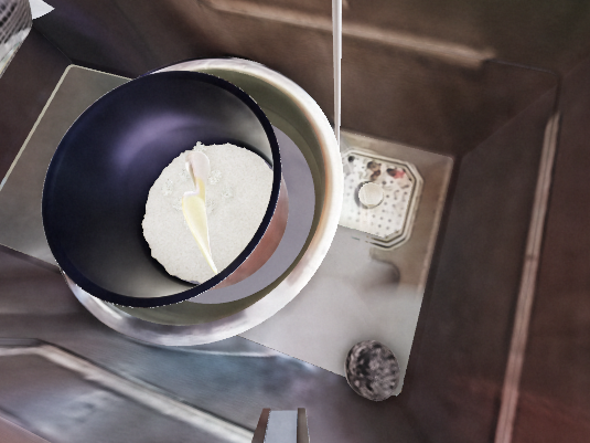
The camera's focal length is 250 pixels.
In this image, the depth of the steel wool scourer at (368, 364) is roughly 27 cm.
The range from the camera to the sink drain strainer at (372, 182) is 35 cm.
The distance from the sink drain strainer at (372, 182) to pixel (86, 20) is 46 cm.
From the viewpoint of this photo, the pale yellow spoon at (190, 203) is 23 cm away.
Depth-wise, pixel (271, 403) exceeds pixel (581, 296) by 9 cm.
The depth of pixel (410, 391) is 28 cm.
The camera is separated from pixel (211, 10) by 27 cm.
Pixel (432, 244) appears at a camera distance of 32 cm.
